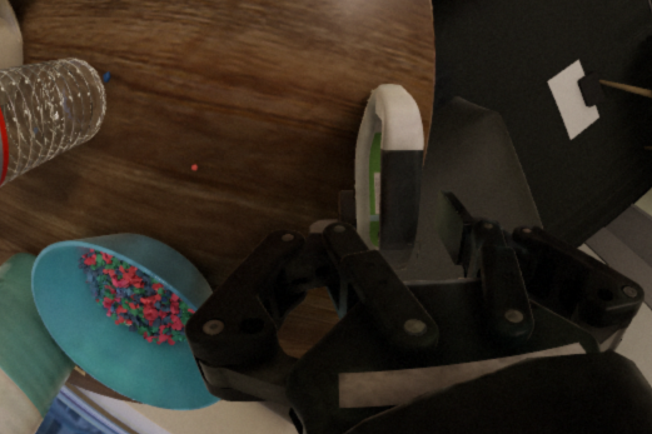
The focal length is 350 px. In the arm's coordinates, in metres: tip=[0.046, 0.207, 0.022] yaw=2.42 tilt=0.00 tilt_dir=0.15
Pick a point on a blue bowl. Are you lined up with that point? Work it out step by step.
Blue bowl: at (58, 280)
Where the gripper would land: (387, 185)
Gap right in the picture: about -0.255 m
Gap up in the picture: about -0.077 m
Picture right, in the arm's axes = (cos(yaw), sin(yaw)) = (cos(2.42), sin(2.42)) = (-0.751, 0.661)
Picture up, in the arm's axes = (-sin(yaw), cos(yaw)) = (-0.661, -0.751)
Move = gap right * picture right + gap up * picture up = -0.255 * (-0.751, 0.661) + (-0.077) * (-0.661, -0.751) = (0.242, -0.111) m
Goal = tip + move = (0.046, 0.207) + (0.242, -0.111) = (0.288, 0.096) m
Distance to move = sqrt(0.242^2 + (-0.111)^2) = 0.266 m
Lined up (within 0.02 m)? 0.266 >= 0.02, so no
